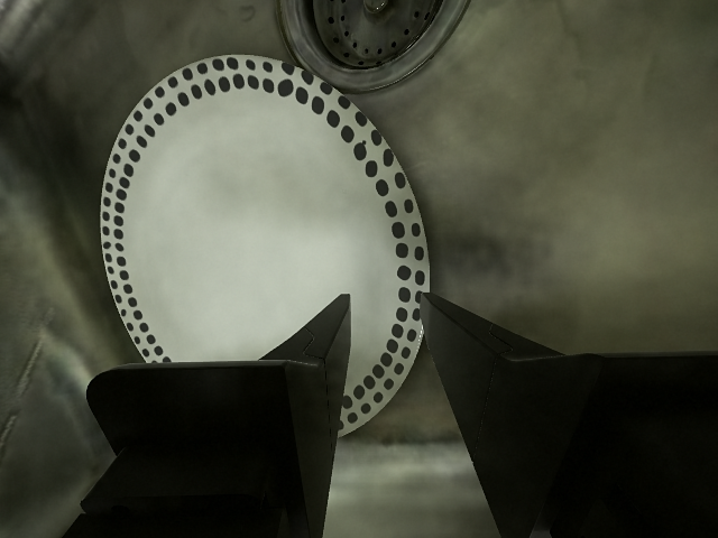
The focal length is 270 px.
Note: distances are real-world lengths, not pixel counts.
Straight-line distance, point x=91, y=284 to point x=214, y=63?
246 mm.
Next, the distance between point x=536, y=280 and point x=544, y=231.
26 mm.
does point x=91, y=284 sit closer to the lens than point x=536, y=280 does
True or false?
False.
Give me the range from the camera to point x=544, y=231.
137 mm.
